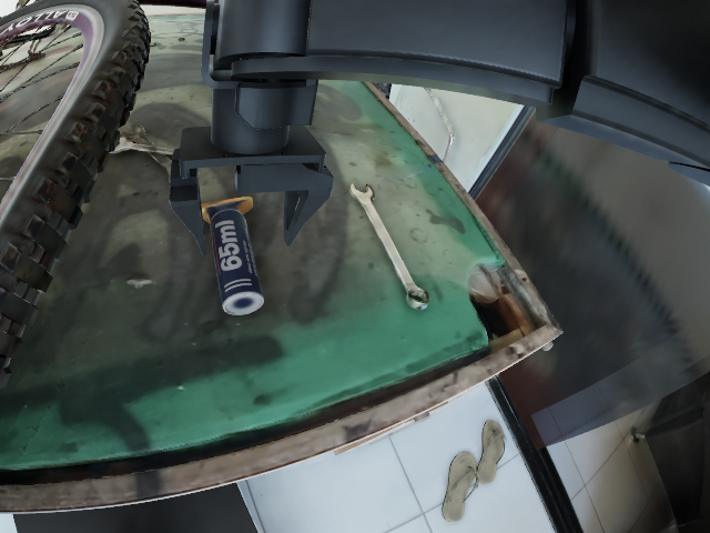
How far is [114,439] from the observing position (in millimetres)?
186

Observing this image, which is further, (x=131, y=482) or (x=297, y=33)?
(x=131, y=482)

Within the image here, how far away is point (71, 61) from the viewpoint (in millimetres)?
464

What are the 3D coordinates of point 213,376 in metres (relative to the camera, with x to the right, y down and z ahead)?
(-0.109, 0.085, 0.243)

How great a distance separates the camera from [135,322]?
245mm

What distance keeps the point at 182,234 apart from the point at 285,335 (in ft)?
0.479

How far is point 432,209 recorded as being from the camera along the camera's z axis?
0.450 metres

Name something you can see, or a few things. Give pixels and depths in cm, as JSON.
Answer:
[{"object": "black tire", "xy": [99, 74], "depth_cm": 15.4}, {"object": "beige flip flop", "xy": [465, 463], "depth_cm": 102.8}]

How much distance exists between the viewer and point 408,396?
0.906 feet

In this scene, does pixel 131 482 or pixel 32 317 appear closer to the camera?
pixel 32 317

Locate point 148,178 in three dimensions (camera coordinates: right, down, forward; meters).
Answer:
(-0.239, -0.102, 0.340)

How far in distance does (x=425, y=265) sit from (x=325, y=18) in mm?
302

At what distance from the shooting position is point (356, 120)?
544 millimetres

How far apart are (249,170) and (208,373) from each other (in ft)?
0.510

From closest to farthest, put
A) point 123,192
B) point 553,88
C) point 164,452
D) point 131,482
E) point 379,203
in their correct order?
point 553,88 → point 131,482 → point 164,452 → point 123,192 → point 379,203

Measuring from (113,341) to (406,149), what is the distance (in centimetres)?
48.1

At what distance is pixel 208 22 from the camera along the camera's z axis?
15.2cm

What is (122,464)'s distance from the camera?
19.1 cm
